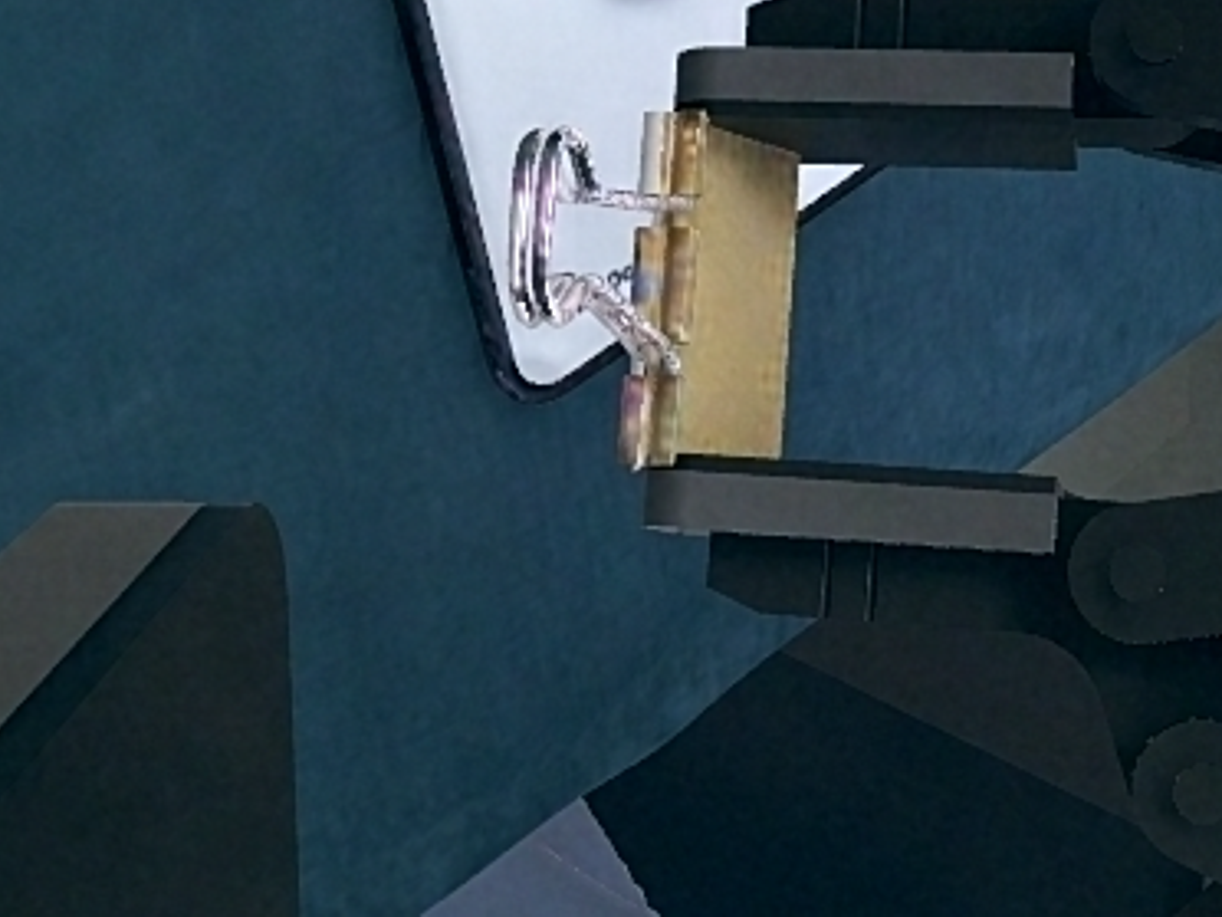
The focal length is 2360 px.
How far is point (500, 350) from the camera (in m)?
0.376
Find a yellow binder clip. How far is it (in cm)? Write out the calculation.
Position in the image: (724, 211)
Edges: (637, 469), (659, 111)
Apparent size = √((659 - 637)² + (469 - 111)²) = 359 px
Physical size ≈ 3.3 cm
Depth = focal length × physical size / apparent size = 2360 × 3.3 / 359 = 21.7 cm
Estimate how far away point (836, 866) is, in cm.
72.9
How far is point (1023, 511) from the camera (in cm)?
20.6
